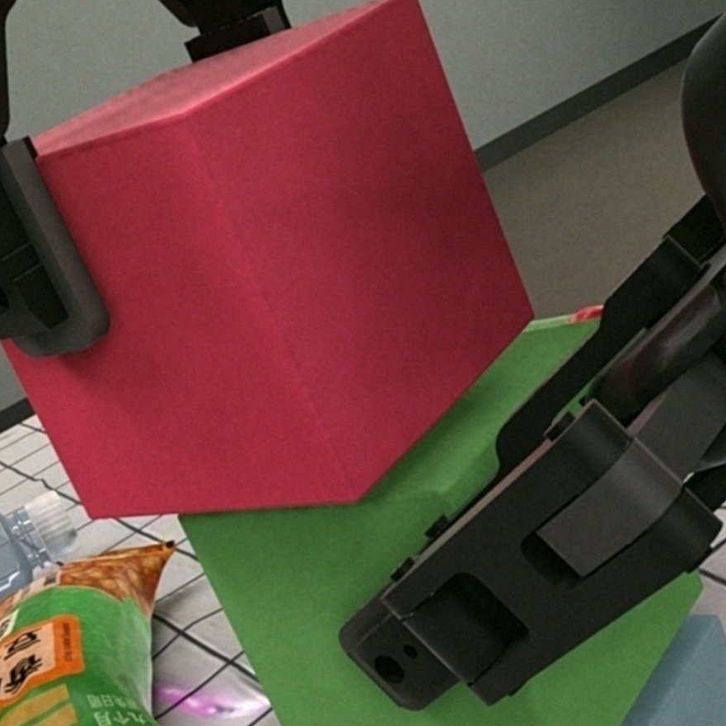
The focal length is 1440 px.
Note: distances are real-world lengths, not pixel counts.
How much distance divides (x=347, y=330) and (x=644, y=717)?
0.373 feet

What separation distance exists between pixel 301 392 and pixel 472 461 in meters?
0.04

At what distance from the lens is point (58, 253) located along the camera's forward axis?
0.808 feet

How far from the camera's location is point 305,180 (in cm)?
24.1

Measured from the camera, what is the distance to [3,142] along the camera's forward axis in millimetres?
245

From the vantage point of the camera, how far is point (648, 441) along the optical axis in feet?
0.65

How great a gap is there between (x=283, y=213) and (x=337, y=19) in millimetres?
53

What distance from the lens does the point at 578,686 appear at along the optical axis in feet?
0.91

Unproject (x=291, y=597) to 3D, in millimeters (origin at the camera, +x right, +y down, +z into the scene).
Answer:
(-14, 47, 289)

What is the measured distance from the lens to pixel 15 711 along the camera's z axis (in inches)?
19.01

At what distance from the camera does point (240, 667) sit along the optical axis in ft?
1.79

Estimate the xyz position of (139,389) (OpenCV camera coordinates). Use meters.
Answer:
(-0.040, 0.005, 0.259)

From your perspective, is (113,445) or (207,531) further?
(207,531)

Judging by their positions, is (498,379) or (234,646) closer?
(498,379)

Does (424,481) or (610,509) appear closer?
(610,509)

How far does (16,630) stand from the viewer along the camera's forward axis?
0.53 metres

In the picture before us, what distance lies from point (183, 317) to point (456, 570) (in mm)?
65
